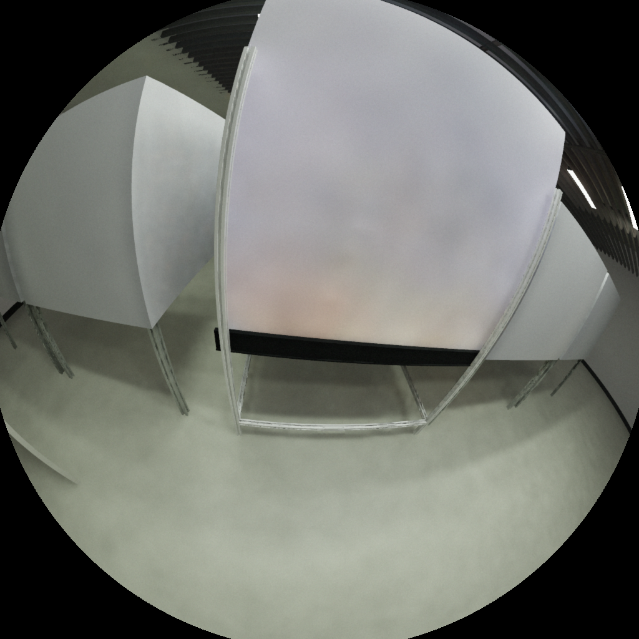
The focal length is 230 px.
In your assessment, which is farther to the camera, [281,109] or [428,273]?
[428,273]

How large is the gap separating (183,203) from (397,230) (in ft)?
2.955

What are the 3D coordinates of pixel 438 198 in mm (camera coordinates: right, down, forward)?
(353, -358, 549)

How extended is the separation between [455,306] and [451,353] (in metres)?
0.253

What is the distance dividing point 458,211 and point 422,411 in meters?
1.238

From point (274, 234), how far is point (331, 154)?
0.269 meters

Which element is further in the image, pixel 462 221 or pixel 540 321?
pixel 540 321

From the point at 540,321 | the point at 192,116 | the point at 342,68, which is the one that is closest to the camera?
the point at 342,68

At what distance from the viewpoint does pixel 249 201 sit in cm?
53.3

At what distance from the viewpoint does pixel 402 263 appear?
672 mm

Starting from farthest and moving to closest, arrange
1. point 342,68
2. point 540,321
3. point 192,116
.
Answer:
point 540,321
point 192,116
point 342,68

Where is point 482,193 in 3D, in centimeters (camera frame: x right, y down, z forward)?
(52.9, -41.0, 52.7)

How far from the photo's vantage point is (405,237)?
62.1 cm

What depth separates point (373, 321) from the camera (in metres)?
0.799

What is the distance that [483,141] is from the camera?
0.423 meters

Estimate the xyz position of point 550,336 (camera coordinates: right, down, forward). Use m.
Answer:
(1.571, 0.112, 0.979)

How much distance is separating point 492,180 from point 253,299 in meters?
0.896

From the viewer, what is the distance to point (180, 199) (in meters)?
0.770

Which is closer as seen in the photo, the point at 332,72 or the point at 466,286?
the point at 332,72

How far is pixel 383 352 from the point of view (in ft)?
2.840

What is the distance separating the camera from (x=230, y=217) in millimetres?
552

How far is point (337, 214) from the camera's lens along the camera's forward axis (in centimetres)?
57.4

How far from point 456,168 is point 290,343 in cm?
80.0
